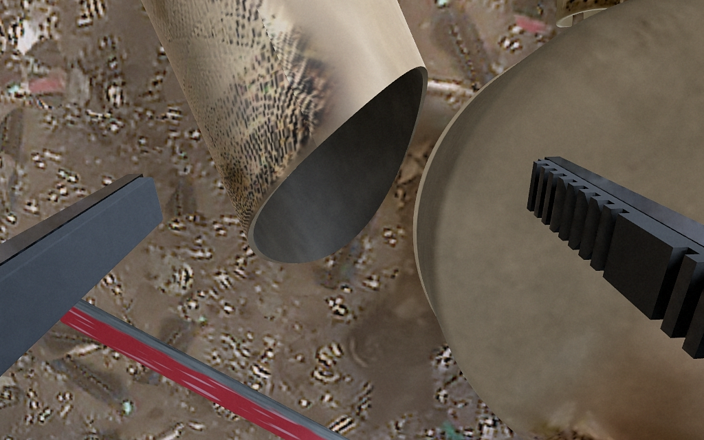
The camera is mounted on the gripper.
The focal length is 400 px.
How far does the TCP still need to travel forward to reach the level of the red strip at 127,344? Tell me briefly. About 9.2 centimetres.
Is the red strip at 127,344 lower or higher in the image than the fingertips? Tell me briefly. The red strip at 127,344 is lower in the image.
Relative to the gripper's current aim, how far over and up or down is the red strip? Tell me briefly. 12.6 centimetres to the left and 12.6 centimetres down.
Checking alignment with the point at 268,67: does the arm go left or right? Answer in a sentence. Pretty sure it's left.
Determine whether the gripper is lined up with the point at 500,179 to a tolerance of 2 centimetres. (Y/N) N
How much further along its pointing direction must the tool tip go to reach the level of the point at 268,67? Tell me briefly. Around 3.6 centimetres forward.
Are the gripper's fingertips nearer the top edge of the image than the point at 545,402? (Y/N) Y.
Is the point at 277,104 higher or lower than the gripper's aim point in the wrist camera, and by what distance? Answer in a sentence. It's 1.6 centimetres up.
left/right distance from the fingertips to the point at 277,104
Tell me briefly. Best guess: 2.0 centimetres to the left.
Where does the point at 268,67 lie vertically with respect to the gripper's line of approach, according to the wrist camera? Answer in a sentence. That's 2.7 centimetres up, gripper frame.
